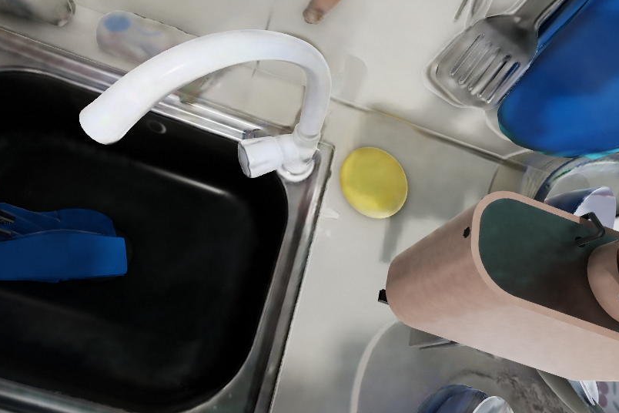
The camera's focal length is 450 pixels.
far object the yellow disc vs the white tap spout: yellow disc
width across the yellow disc (millimeters): 94
the white tap @ (299, 166) depth value (millimeters): 555
